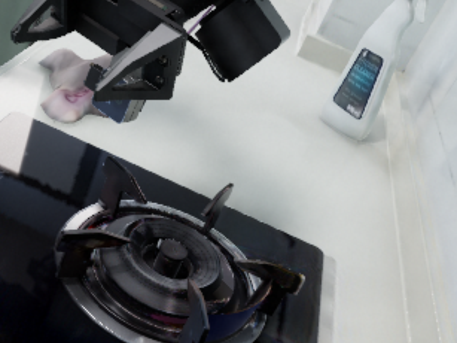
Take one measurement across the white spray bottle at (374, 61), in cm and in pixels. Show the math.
Actual span ≈ 7.0 cm
Opposite edges: (354, 51), (394, 71)
Span in pixels = √((394 - 354)² + (71 - 51)²) = 45 px
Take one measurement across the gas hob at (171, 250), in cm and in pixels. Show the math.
Actual span ≈ 21.2 cm
Opposite edges: (96, 202), (272, 315)
Span in pixels = √((272 - 96)² + (315 - 202)²) = 209 px
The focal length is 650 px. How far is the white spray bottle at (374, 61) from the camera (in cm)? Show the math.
Distance = focal length · actual span / span in pixels = 650 · 7.0 / 45 = 101.1 cm
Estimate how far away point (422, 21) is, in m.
0.967
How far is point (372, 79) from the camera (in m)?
1.024
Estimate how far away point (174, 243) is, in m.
0.627
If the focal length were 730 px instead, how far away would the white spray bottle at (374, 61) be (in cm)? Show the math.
Distance = focal length · actual span / span in pixels = 730 · 7.0 / 45 = 113.6 cm
